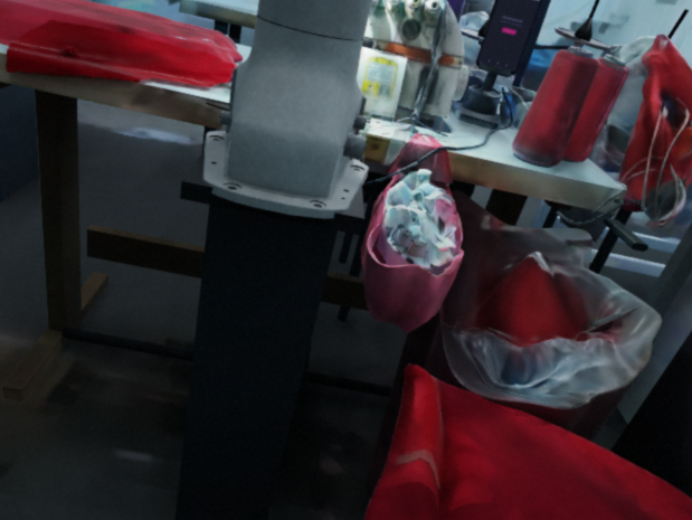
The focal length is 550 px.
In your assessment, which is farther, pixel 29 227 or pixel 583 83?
pixel 29 227

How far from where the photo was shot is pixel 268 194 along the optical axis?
1.646ft

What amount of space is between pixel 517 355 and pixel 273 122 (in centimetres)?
53.4

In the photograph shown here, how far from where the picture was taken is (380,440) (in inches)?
43.54

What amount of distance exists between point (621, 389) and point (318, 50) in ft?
2.004

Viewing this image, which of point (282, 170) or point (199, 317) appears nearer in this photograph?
point (282, 170)

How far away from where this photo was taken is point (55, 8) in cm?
97.6

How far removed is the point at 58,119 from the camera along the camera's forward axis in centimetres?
108.1

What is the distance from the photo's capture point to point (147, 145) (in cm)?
263.1

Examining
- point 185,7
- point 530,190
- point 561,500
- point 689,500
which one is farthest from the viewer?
point 185,7

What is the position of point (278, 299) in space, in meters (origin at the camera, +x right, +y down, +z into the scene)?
(-0.079, 0.046, 0.638)

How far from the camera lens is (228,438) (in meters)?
0.745

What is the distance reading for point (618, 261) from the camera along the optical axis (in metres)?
2.134

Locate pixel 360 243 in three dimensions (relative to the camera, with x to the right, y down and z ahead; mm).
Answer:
(41, -47, 1570)

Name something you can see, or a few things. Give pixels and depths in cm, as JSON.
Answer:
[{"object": "red thread cone", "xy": [575, 75], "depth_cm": 82.0}]

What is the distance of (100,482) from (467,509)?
0.781m

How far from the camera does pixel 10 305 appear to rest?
1408 millimetres

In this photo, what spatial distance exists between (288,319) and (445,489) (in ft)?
0.845
